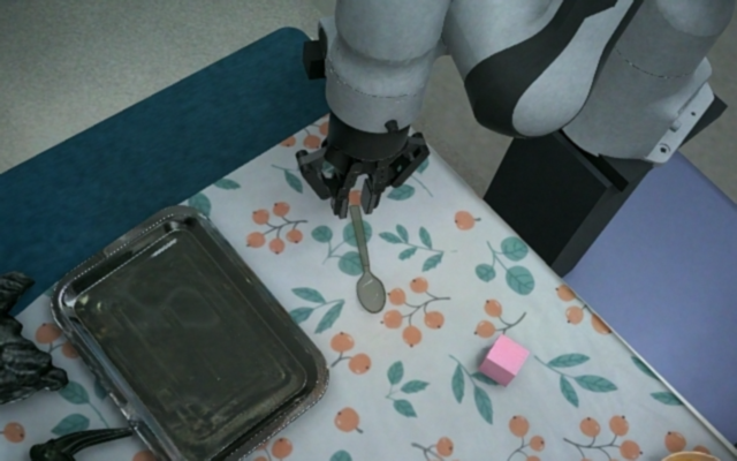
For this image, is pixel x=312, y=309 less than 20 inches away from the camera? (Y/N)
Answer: N.
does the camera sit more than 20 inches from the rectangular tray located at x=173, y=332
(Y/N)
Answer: Y.
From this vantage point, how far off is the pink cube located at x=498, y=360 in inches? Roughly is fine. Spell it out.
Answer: Thirty-six inches.
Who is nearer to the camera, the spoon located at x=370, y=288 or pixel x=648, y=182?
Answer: The spoon located at x=370, y=288.
